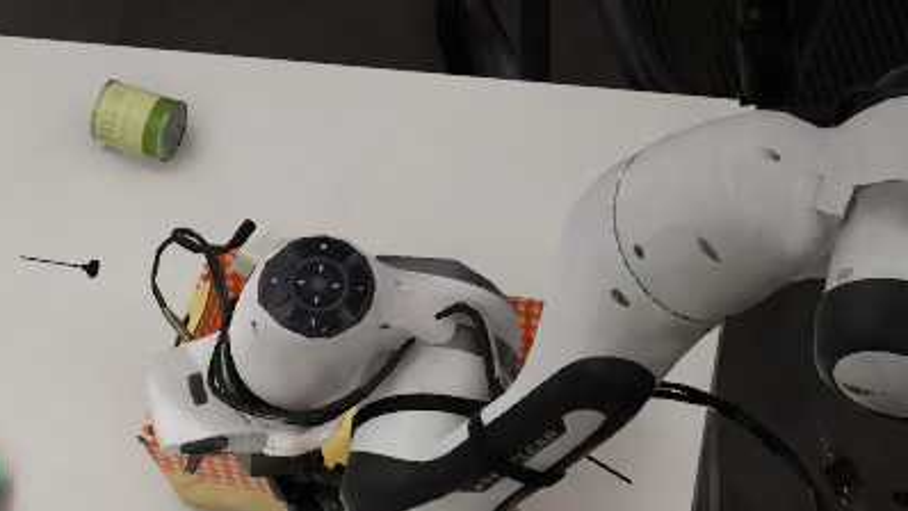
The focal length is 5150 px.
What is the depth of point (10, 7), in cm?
494.6
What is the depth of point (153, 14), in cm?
492.5
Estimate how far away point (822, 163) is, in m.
2.894
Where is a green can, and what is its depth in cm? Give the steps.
Location: (115, 126)
Endpoints: (93, 106), (184, 134)
Size in the image = √((184 − 93)² + (134 − 106)²) = 95 px
True size ≈ 7.2 cm
Depth = focal length × true size ÷ size in the image = 5150 × 7.2 ÷ 95 = 390.3 cm
